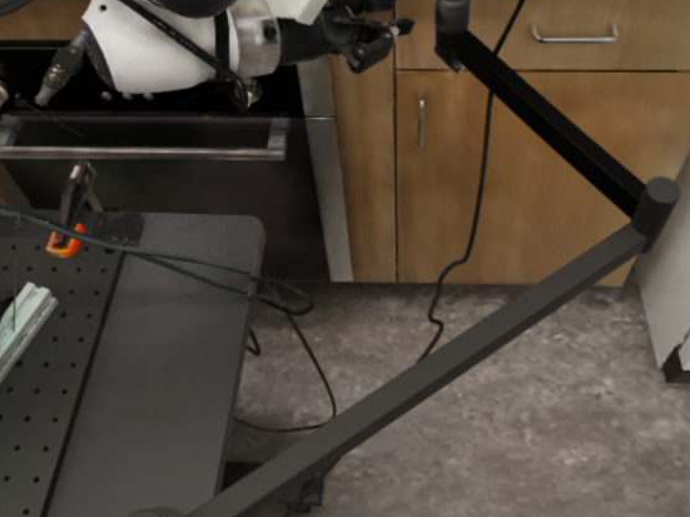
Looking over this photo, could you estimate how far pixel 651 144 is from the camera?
3.432 feet

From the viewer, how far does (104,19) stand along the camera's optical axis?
637 millimetres

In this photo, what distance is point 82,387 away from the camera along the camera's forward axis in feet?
2.176

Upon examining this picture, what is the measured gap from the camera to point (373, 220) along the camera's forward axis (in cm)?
126.5

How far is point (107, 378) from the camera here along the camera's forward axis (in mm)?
675

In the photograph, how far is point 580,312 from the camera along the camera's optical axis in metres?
1.501

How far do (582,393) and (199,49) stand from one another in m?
1.072

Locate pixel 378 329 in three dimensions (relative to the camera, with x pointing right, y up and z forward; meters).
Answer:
(0.074, -0.148, 1.513)

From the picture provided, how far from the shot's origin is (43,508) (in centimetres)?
60.6

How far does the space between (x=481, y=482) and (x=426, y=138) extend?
66.7 centimetres

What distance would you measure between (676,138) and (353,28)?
56.5cm

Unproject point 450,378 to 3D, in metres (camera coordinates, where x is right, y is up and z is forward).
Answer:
(0.072, -0.081, 0.483)

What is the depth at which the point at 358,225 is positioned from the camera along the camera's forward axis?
1.282 meters

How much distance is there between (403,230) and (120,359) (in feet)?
2.282

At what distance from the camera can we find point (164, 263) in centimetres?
65.6

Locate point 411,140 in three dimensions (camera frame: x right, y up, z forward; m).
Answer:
(0.104, 0.184, 1.076)
